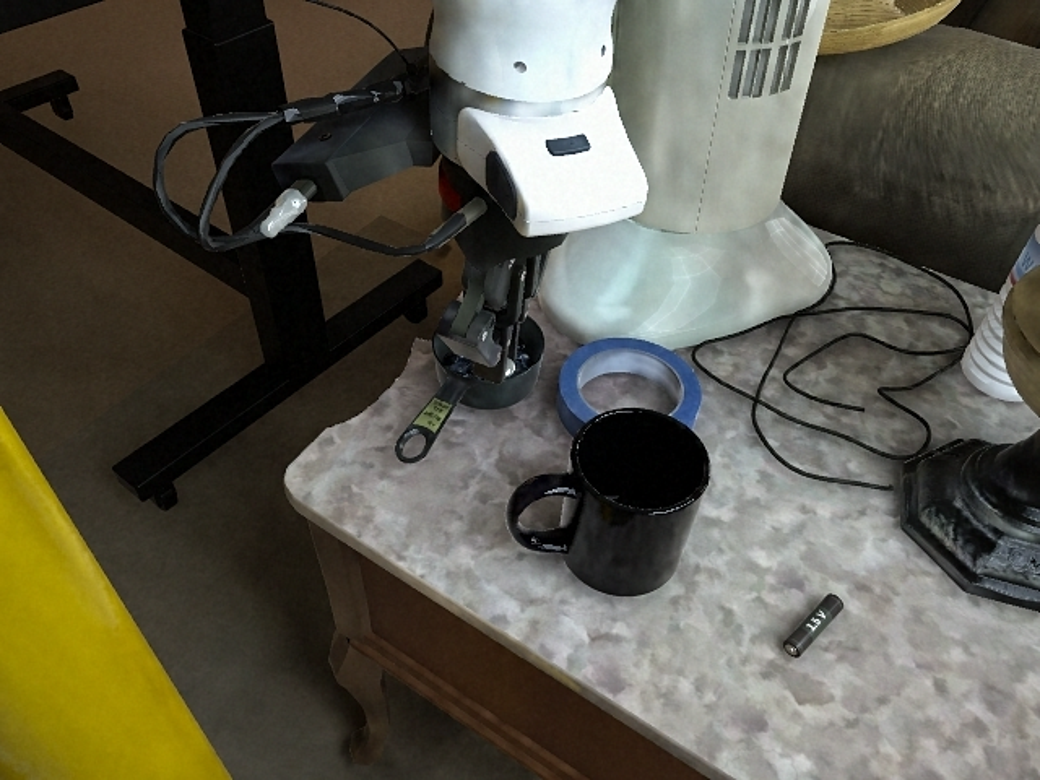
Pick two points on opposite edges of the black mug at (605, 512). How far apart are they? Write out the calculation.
Real size ≈ 11.7 cm
Endpoints: (570, 571), (664, 414)
Size in pixels = √((664 − 570)² + (571 − 414)²) = 183 px
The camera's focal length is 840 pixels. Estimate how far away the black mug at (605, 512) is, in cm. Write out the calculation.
Depth = focal length × real size ÷ size in pixels = 840 × 11.7 ÷ 183 = 53.7 cm
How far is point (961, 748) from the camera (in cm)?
47.8
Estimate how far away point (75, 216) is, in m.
1.707
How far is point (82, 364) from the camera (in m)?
1.422
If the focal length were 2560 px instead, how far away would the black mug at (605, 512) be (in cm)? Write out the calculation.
Depth = focal length × real size ÷ size in pixels = 2560 × 11.7 ÷ 183 = 163.7 cm
